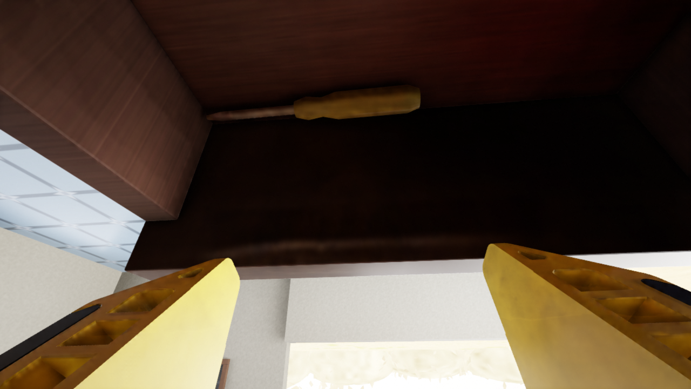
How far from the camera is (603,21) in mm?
143

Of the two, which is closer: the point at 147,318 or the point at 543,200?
the point at 147,318

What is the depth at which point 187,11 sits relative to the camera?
0.451 feet

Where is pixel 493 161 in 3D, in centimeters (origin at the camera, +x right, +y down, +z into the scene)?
(8.9, -2.0, 16.2)

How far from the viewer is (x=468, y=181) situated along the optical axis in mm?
156

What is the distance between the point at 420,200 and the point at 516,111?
0.100m

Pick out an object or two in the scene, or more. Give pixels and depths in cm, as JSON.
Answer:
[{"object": "screwdriver", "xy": [337, 104], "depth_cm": 17.0}]

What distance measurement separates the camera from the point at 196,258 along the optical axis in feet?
0.477

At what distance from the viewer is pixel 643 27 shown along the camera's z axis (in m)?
0.146

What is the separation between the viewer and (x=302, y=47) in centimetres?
15.4

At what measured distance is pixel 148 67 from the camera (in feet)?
0.471

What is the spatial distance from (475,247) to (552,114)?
0.378 feet

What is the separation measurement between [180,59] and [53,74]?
0.234 feet

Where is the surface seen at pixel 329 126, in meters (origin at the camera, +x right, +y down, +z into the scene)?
(-0.012, -0.049, 0.191)

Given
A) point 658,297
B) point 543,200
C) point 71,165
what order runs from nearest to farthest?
point 658,297
point 71,165
point 543,200

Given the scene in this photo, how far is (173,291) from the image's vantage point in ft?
0.246

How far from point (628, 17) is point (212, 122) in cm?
25.8

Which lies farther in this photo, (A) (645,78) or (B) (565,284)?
(A) (645,78)
